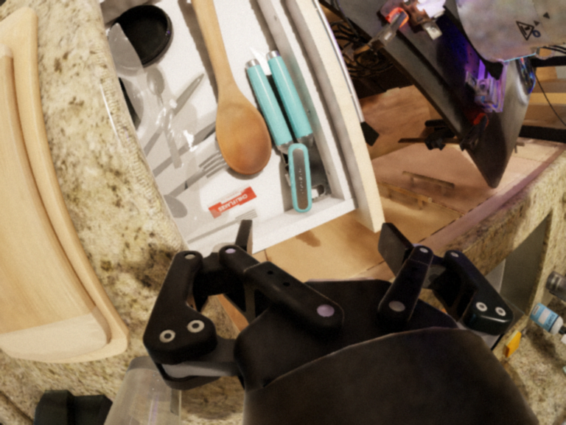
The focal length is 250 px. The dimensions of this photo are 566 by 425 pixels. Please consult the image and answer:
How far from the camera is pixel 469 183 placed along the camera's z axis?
509 mm

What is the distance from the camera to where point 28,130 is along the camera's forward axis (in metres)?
0.139

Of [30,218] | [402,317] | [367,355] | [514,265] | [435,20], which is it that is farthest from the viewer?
[514,265]

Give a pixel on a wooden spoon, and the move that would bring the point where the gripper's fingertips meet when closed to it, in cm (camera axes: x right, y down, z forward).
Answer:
(245, 122), offset (-7.1, -12.4, 12.8)

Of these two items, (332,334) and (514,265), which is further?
(514,265)

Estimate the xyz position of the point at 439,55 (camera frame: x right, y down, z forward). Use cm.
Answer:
(26.8, -26.8, 31.0)

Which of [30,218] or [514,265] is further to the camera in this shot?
[514,265]

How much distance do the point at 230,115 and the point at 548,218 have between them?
74.0cm

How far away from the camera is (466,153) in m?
0.690

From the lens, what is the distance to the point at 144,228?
0.672 feet

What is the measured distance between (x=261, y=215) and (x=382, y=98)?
1.034 meters

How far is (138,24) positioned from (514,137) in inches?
31.20

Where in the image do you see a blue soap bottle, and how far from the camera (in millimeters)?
[547, 314], 407 millimeters

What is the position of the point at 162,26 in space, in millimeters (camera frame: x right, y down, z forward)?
(-165, -254, 249)

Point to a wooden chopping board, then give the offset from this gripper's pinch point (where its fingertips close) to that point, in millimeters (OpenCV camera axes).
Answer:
(115, 344), offset (-216, 142, 39)

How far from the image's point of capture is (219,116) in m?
0.281

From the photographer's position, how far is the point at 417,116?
111.8 centimetres

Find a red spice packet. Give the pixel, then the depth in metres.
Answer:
(228, 200), 0.335 metres

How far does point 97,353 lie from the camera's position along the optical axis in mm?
214

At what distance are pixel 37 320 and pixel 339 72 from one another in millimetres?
453

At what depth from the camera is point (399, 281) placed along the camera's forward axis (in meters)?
0.087
